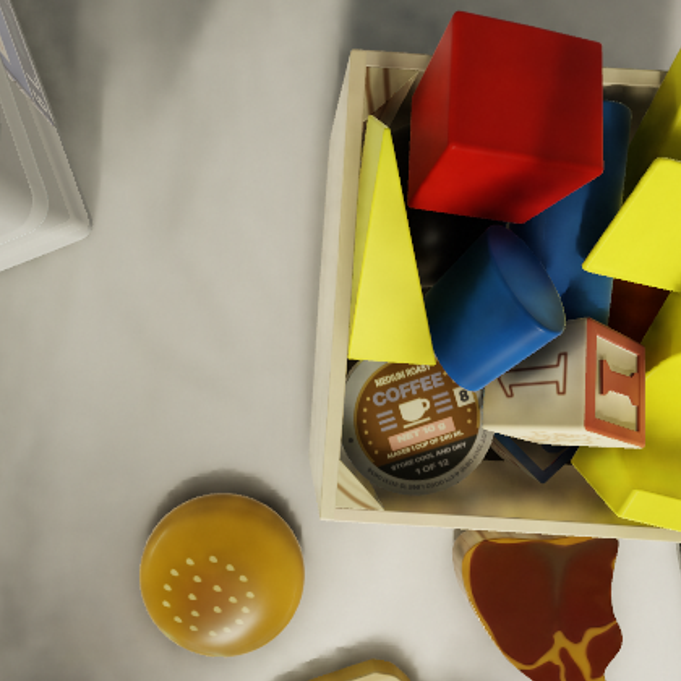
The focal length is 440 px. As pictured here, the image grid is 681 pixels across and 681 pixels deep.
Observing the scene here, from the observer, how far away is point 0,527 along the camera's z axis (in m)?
0.17

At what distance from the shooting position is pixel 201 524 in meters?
0.17

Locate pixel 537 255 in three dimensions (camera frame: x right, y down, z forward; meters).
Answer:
(0.055, -0.023, 0.137)

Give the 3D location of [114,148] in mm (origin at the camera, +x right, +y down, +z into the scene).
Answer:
(-93, -77, 175)

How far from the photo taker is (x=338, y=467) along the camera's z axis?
0.13 metres

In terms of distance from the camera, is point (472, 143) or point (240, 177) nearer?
point (472, 143)

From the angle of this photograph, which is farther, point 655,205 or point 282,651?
point 282,651

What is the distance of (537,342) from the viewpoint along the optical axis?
0.12 metres

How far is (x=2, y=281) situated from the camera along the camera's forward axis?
0.559 ft

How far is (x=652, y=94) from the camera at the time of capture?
14.0 cm

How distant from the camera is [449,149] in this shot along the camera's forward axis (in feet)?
0.34

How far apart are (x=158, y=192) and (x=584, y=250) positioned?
15.2cm

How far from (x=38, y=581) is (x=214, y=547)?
0.09 m

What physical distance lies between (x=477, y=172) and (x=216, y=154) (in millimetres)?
112

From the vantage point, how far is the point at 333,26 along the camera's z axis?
0.604 feet

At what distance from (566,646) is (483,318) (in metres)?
0.16

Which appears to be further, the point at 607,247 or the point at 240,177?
the point at 240,177
